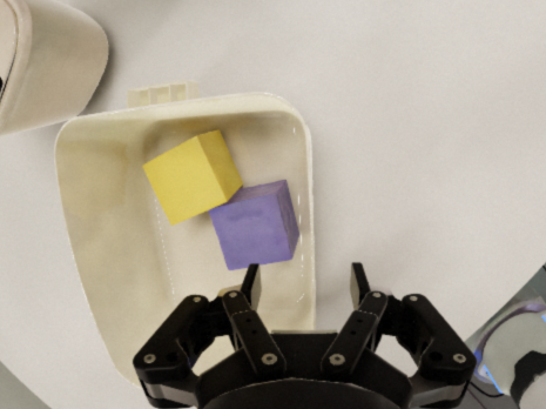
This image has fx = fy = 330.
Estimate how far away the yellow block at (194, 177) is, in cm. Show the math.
Actual size ~ 6.0 cm
Opposite edges: (179, 144), (209, 209)
Size in pixels = sqrt((209 - 179)**2 + (209 - 144)**2) = 72 px
Distance = focal length * actual size / size in pixels = 330 * 6.0 / 72 = 27.5 cm
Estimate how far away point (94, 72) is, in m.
0.270
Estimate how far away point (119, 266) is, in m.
0.273
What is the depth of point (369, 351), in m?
0.127
